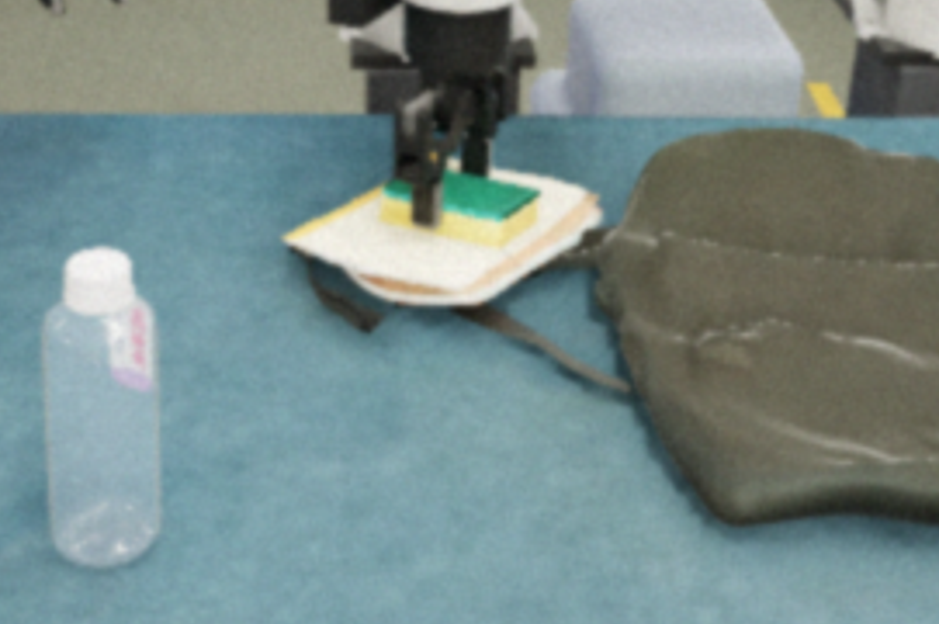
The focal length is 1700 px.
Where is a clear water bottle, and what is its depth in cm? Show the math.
Position in the image: (116, 459)
Edge pixels: (45, 431), (159, 431)
Apparent size = 159 - 45 = 114 px
Actual size ≈ 6.0 cm
Depth = focal length × actual size / apparent size = 1700 × 6.0 / 114 = 89.5 cm
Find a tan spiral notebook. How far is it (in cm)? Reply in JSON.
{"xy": [528, 261], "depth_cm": 120.3}
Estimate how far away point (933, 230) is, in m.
1.235
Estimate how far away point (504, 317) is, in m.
1.177
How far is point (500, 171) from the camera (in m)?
1.340
